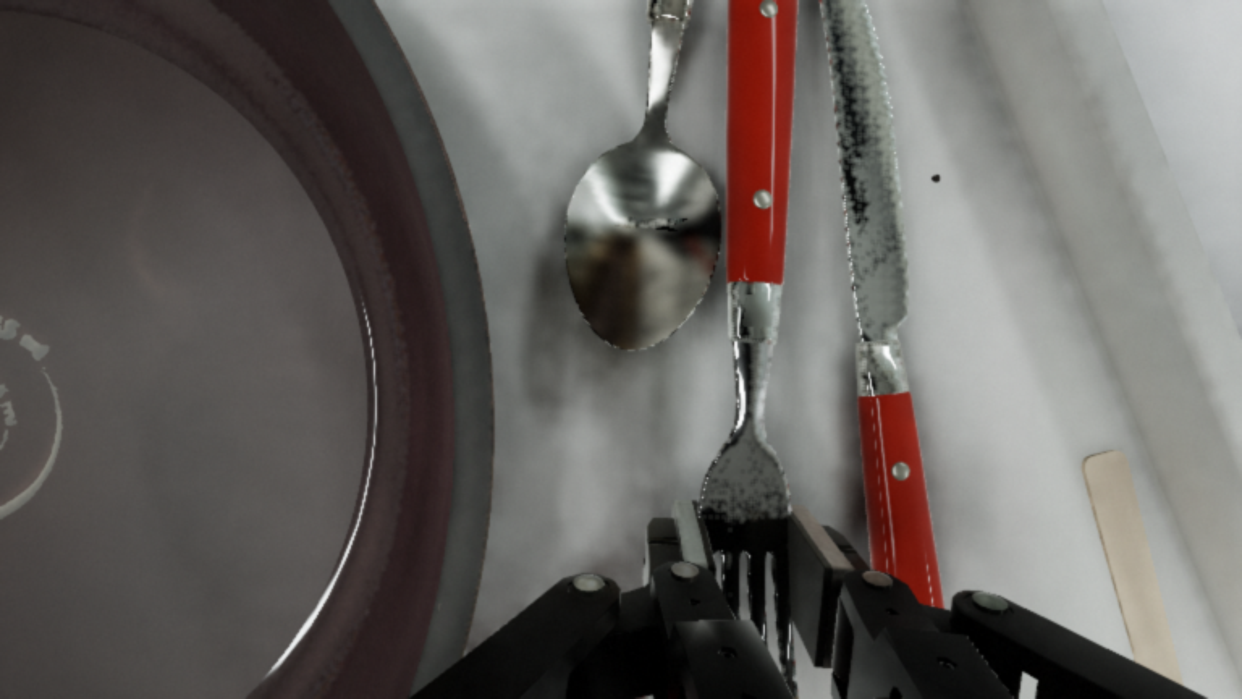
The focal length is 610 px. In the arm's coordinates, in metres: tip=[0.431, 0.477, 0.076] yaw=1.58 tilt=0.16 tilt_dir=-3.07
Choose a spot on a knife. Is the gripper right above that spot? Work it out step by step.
Knife: at (861, 110)
Going straight down, the gripper lands at: (725, 527)
Gap right in the image ≈ 0.032 m
Gap up in the image ≈ 0.118 m
Image right, in the arm's axes = (cos(yaw), sin(yaw)) = (cos(1.58), sin(1.58)) = (-0.009, 1.000)
Image up, in the arm's axes = (-sin(yaw), cos(yaw)) = (-1.000, -0.009)
Move = gap right × image right + gap up × image up = 0.032 × (-0.009, 1.000) + 0.118 × (-1.000, -0.009) = (-0.118, 0.031) m
New position = tip + move = (0.431, 0.477) + (-0.118, 0.031) = (0.313, 0.508) m
Distance to move = √((-0.118)² + 0.031²) = 0.122 m
Lined up (within 0.02 m)? 0.122 ≥ 0.02, so no
